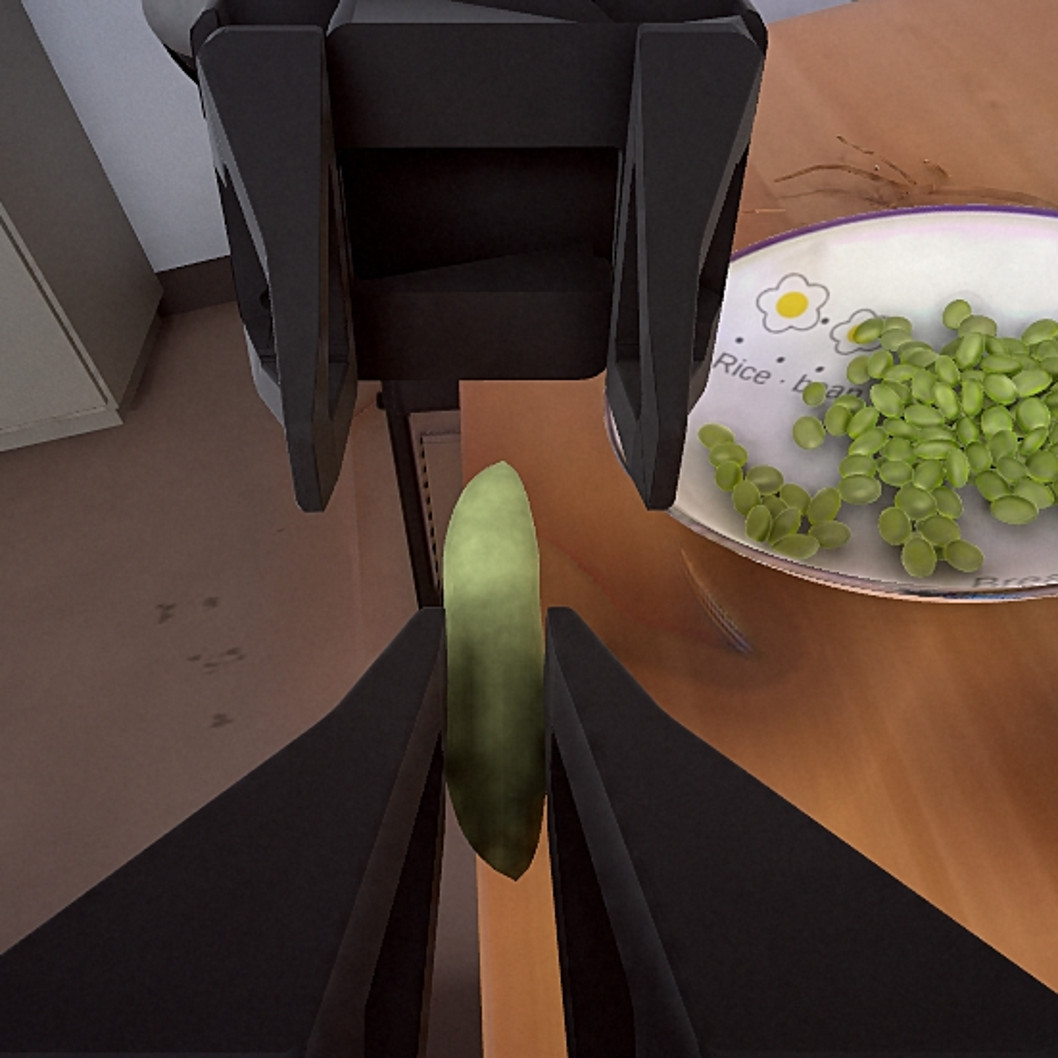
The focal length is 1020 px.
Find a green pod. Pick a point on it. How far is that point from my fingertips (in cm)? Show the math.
Where the fingertips would meet: at (495, 648), depth ≈ 12.2 cm
Green pod: at (513, 667), depth ≈ 12.3 cm
Forward = object depth − fingertip depth = 12.3 − 12.2 = 0.1 cm
Right of the fingertips ≈ 0.2 cm
Down from the fingertips ≈ 0.2 cm
Distance = √(forward² + right² + down²) = √(0.1² + 0.2² + 0.2²) = 0.3 cm
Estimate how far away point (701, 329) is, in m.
0.186
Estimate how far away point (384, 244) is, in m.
0.213
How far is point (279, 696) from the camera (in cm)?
137.0
